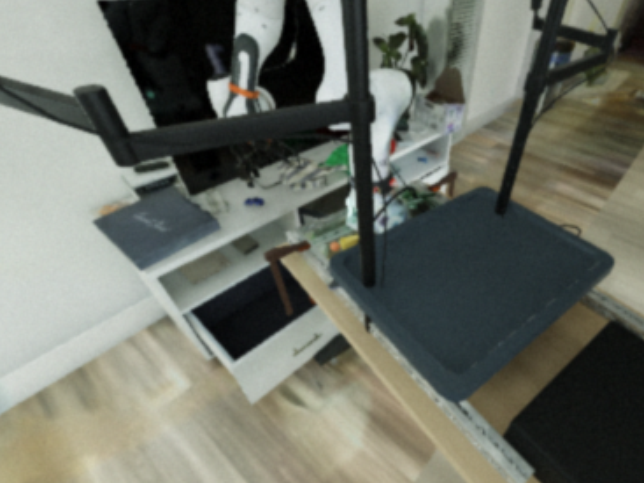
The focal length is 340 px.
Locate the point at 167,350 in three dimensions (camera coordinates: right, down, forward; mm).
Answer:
(-637, 506, 1750)

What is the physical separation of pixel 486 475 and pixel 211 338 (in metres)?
1.01

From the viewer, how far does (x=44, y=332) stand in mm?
1636

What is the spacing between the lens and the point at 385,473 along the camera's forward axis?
114.9cm

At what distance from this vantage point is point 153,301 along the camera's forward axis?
1.84 metres

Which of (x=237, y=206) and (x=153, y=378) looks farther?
(x=153, y=378)

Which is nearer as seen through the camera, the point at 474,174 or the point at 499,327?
the point at 499,327

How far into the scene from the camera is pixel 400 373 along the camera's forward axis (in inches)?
27.16

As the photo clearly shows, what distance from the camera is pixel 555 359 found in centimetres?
63.2

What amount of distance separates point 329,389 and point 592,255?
3.752 feet

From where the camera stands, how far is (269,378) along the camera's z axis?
1.31m

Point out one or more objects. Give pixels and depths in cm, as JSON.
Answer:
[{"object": "dark blue flat box", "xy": [157, 229], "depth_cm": 133.7}, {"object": "potted plant", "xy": [420, 69], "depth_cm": 174.1}]

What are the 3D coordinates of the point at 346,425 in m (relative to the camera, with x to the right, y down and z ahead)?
(0.116, 0.727, 1.309)

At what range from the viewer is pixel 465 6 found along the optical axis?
2078 mm

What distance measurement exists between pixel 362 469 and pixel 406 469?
0.519 ft

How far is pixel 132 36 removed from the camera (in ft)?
3.94

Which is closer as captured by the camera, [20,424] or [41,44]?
[41,44]

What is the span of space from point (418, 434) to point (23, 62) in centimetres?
170.8
